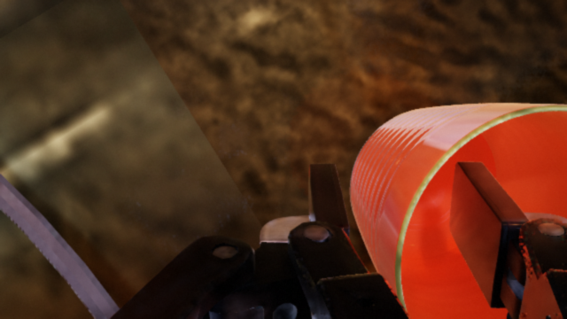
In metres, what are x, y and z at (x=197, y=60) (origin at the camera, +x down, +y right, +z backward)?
(-0.034, -0.030, -0.217)

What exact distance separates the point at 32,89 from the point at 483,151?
0.16 m

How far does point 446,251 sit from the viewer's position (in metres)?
0.24

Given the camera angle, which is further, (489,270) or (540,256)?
(489,270)

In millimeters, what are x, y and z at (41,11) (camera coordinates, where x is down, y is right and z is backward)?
(-49, -80, -207)

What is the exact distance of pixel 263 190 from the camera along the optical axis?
0.752 ft

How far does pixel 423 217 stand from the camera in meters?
0.24

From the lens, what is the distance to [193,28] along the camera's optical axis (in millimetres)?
215

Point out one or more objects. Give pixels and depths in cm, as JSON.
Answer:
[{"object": "long thin strip", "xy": [81, 274], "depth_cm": 18.7}]

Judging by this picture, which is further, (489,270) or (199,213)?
(199,213)

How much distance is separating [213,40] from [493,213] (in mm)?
118

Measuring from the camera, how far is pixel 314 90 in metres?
0.23

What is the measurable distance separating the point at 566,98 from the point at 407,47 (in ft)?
0.22

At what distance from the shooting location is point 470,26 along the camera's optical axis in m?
0.23

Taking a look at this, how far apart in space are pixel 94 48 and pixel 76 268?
0.07m

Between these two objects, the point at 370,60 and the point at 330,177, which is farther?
the point at 370,60

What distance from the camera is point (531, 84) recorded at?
0.776ft

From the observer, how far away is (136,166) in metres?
0.22
